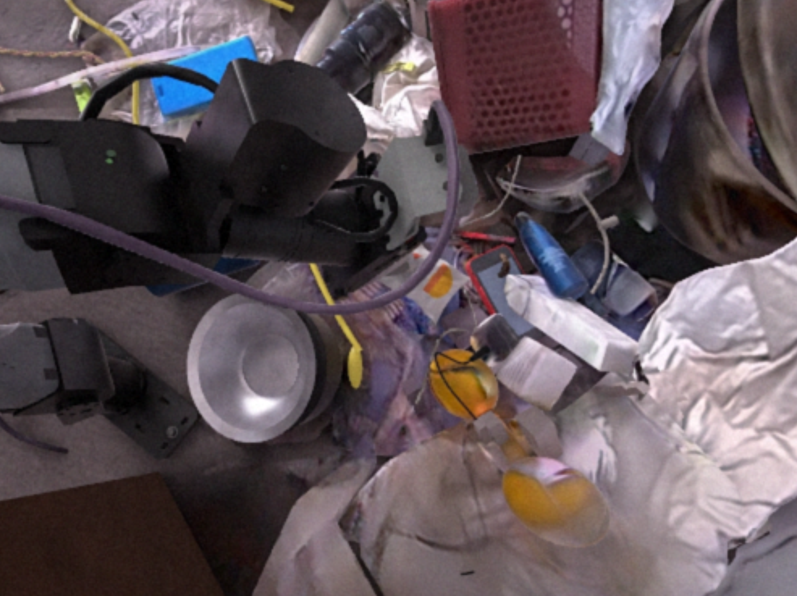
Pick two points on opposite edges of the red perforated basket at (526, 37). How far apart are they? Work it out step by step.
Physical size ≈ 15.3 cm
Opposite edges: (438, 74), (602, 44)
Size in the image = sqrt((602 - 438)^2 + (74 - 44)^2) = 167 px
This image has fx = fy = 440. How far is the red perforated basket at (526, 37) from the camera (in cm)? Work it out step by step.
Depth = focal length * physical size / size in the image = 440 * 15.3 / 167 = 40.3 cm
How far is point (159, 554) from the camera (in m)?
0.43
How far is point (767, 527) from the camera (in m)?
0.41
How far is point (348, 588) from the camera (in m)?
0.40
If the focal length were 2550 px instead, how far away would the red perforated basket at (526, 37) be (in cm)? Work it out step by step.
Depth = focal length * physical size / size in the image = 2550 * 15.3 / 167 = 233.6 cm
